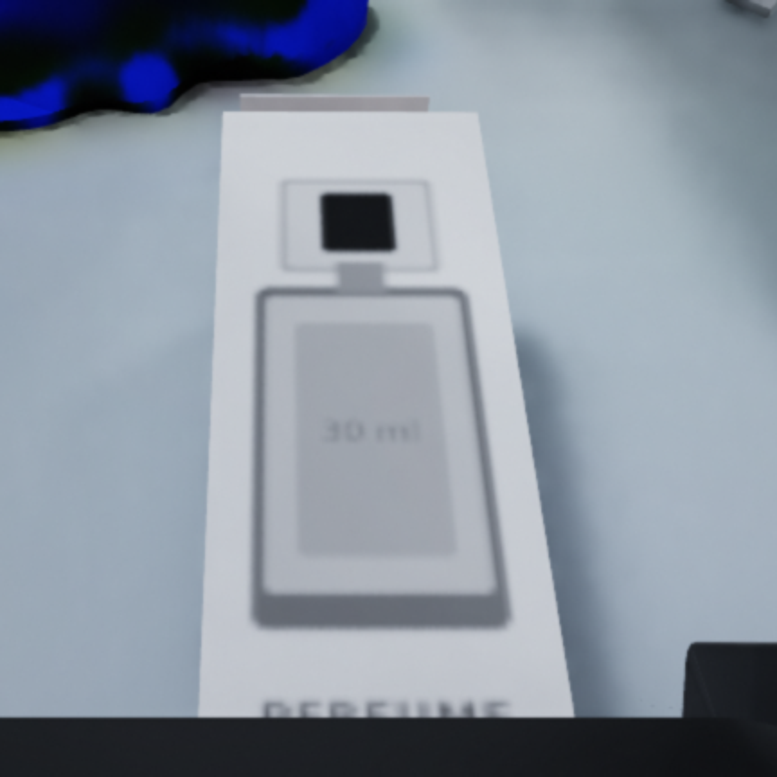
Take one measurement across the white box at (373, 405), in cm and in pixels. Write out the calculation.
Actual size ≈ 4.1 cm
Edges: (210, 405), (524, 405)
Apparent size = 524 - 210 = 314 px
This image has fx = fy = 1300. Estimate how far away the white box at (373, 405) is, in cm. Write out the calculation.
Depth = focal length × actual size / apparent size = 1300 × 4.1 / 314 = 17.0 cm
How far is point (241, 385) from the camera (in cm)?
17.2
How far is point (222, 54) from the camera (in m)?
0.28
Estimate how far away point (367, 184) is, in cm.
19.8
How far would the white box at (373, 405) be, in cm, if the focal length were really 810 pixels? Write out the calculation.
Depth = focal length × actual size / apparent size = 810 × 4.1 / 314 = 10.6 cm
